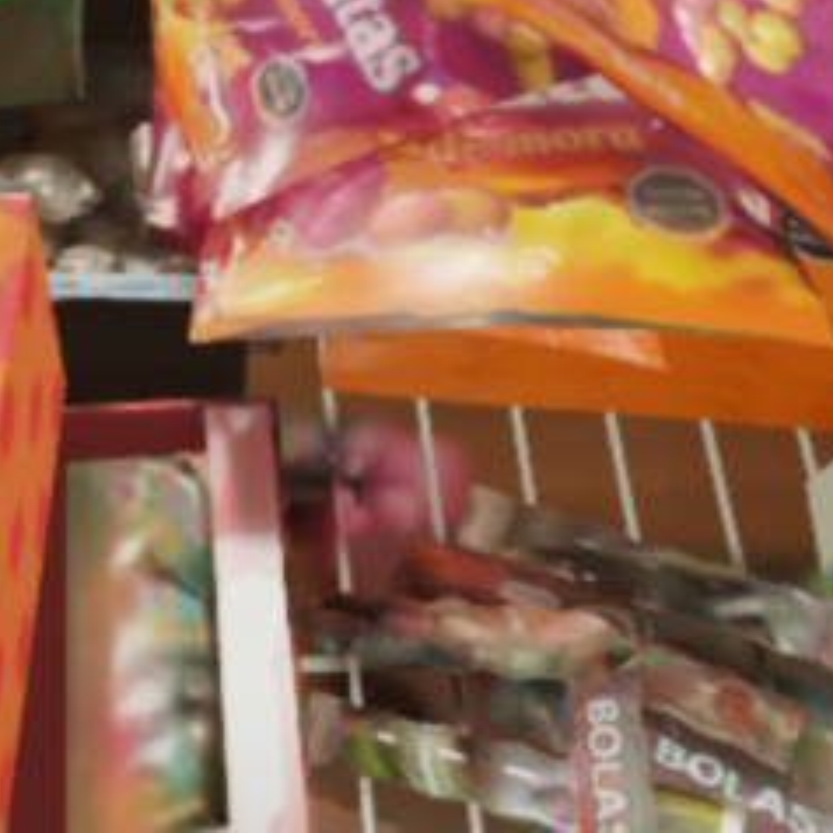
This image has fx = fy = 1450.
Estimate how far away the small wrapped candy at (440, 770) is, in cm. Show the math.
True size ≈ 1.6 cm
Edges: (433, 797), (452, 728)
Apparent size = √((452 - 433)² + (797 - 728)²) = 72 px
Depth = focal length × true size / apparent size = 1450 × 1.6 / 72 = 32.2 cm
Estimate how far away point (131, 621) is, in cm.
32.3
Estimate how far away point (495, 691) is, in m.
0.358
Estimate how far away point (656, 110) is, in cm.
27.8
